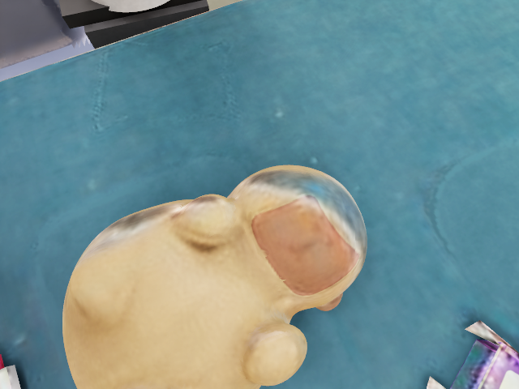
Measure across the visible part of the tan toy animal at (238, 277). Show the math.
Physical size ≈ 17.4 cm
Edges: (70, 277), (356, 277)
Size in pixels = 356 - 70 = 286 px
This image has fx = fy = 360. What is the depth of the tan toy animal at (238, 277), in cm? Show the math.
Depth = focal length * physical size / size in pixels = 360 * 17.4 / 286 = 21.9 cm
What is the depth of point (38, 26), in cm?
52.2
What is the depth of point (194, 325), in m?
0.20
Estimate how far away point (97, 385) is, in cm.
20.5
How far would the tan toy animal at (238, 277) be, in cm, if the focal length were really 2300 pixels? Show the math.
Depth = focal length * physical size / size in pixels = 2300 * 17.4 / 286 = 139.9 cm
